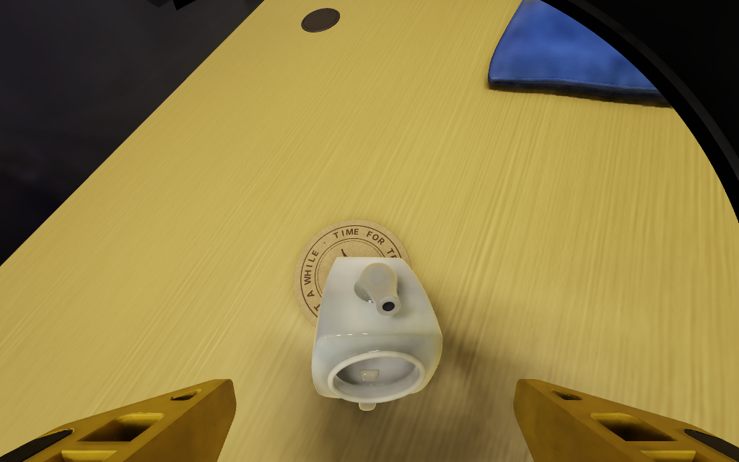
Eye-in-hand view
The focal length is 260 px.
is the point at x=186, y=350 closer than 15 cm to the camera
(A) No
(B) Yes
(A) No

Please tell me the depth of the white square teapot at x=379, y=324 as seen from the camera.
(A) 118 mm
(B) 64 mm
(A) 118 mm

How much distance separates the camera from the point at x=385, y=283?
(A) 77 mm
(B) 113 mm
(B) 113 mm

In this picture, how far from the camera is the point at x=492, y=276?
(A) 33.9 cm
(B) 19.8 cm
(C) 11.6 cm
(B) 19.8 cm

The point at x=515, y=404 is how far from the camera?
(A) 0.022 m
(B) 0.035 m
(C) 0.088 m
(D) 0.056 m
(C) 0.088 m

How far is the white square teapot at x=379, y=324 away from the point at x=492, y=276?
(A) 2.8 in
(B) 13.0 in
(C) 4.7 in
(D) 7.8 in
(C) 4.7 in

